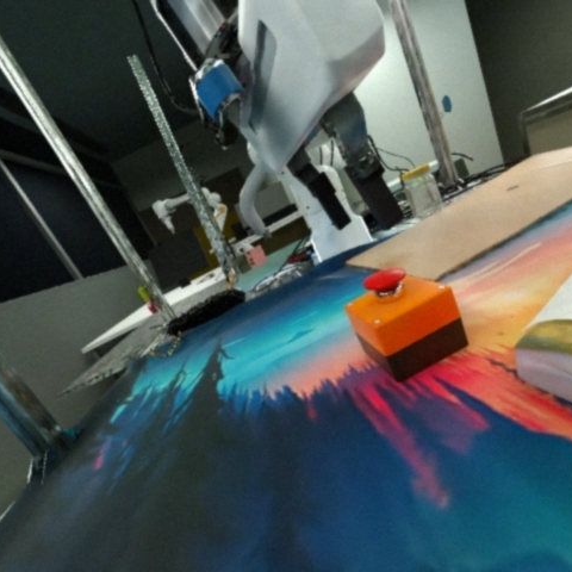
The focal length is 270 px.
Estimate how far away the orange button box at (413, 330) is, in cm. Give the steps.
True size ≈ 9.6 cm
Opposite edges: (380, 270), (432, 364)
Size in the image = sqrt((432 - 380)^2 + (364 - 270)^2) = 107 px
Depth = focal length * true size / size in the image = 270 * 9.6 / 107 = 24.2 cm
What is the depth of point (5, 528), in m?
0.301
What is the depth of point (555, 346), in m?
0.151
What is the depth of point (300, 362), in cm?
34.6
